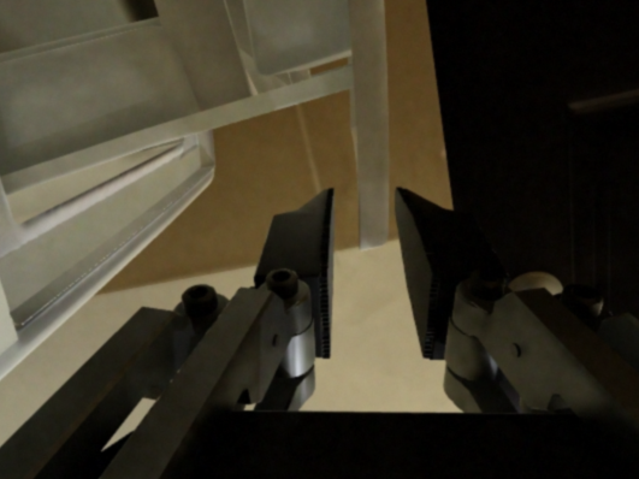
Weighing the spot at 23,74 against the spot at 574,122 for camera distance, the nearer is the spot at 23,74.
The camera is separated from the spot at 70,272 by 14.0cm.
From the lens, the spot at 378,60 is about 7.5cm away.
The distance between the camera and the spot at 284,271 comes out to 7.3cm.
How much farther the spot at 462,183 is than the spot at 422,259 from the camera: 42.6cm.
